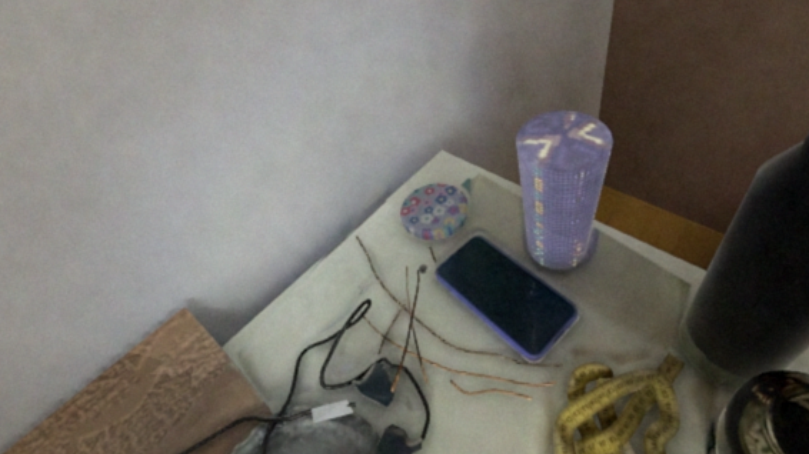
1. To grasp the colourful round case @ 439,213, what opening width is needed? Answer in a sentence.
Edge to edge, the colourful round case @ 439,213 spans 9.3 centimetres.
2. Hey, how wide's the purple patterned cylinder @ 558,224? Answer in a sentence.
The purple patterned cylinder @ 558,224 measures 8.0 centimetres across.
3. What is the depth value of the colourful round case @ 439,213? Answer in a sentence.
The colourful round case @ 439,213 lies at roughly 59.0 centimetres from the camera.
